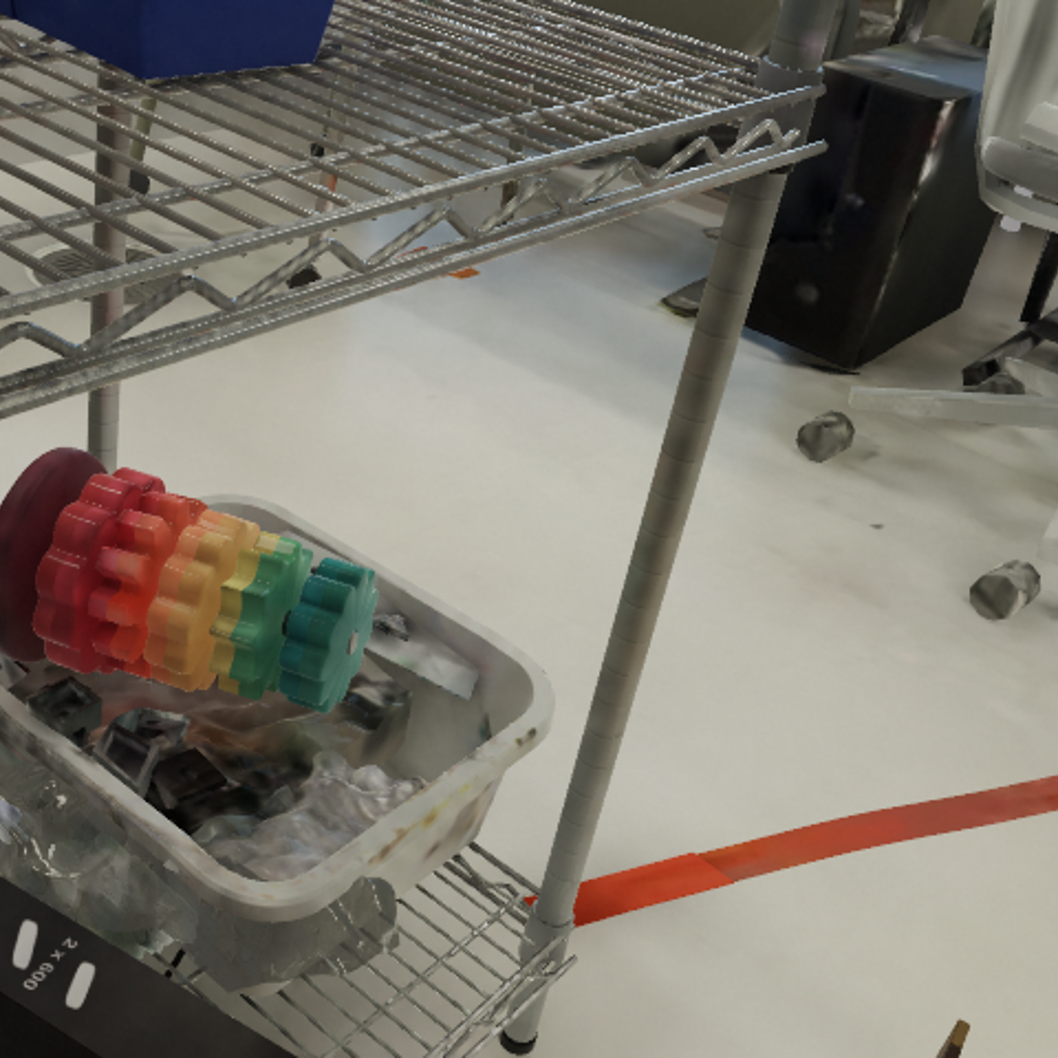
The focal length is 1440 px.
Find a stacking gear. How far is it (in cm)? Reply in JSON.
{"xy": [344, 611], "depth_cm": 91.1}
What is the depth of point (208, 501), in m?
1.158
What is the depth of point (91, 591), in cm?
94.3
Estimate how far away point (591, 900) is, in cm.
121.4
